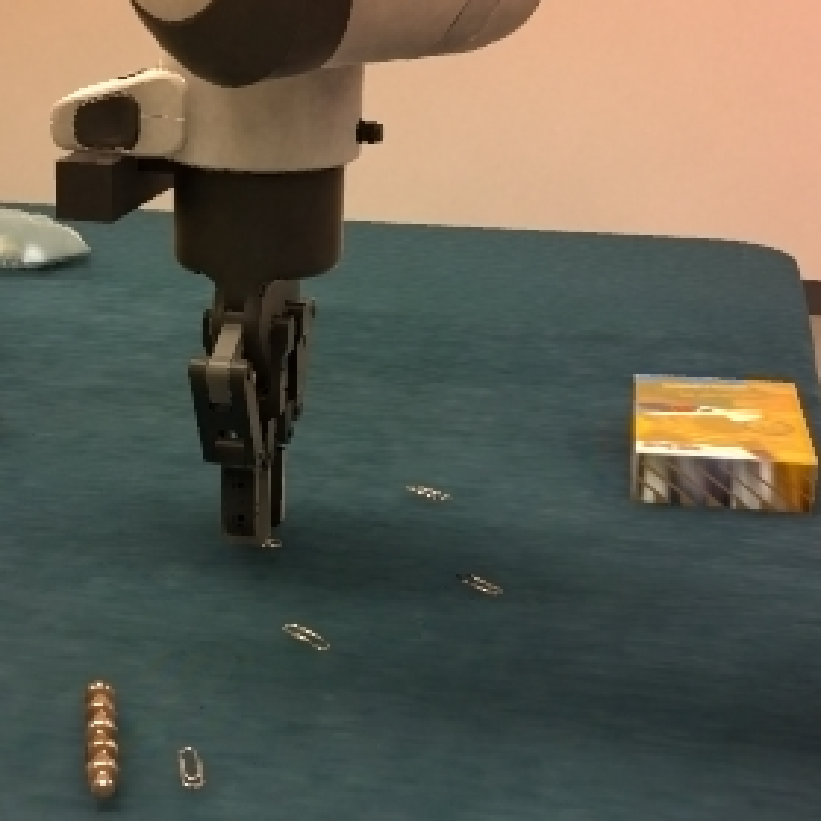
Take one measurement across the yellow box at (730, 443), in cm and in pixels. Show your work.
Actual span ≈ 8.8 cm
Edges: (633, 437), (811, 448)
Span in the image = sqrt((811 - 633)^2 + (448 - 437)^2) = 178 px
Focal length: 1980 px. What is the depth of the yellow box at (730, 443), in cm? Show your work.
Depth = focal length * actual span / span in the image = 1980 * 8.8 / 178 = 97.9 cm
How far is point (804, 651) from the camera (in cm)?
81.7
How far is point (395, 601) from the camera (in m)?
0.86
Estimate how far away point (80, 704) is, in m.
0.76
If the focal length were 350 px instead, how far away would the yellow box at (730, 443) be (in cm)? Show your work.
Depth = focal length * actual span / span in the image = 350 * 8.8 / 178 = 17.3 cm
